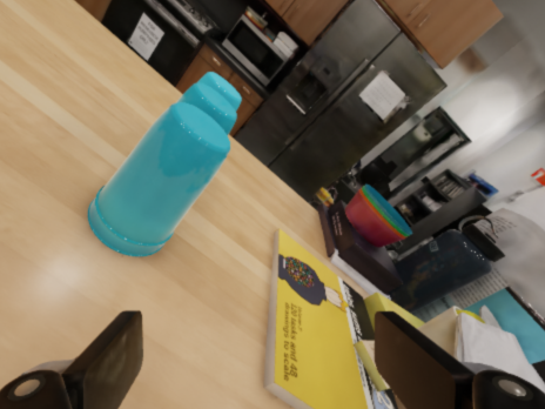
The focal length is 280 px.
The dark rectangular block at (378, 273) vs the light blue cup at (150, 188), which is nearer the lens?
the light blue cup
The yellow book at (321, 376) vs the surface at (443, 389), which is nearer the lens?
the surface at (443, 389)
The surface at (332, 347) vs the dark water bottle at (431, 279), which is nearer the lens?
the surface at (332, 347)
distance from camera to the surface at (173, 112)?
about 17 centimetres
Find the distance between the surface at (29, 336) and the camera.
about 14 centimetres
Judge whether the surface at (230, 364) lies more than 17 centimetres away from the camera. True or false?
true
